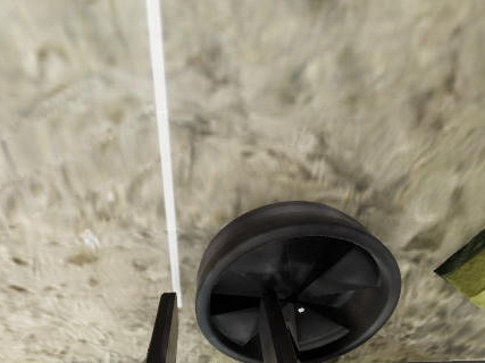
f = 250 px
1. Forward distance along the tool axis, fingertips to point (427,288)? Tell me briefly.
About 1.9 cm.
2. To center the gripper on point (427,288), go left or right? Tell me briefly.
Right, that's it.
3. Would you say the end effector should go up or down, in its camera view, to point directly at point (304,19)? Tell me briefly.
Go up to aim at point (304,19).
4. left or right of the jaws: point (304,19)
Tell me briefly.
I'm going with right.
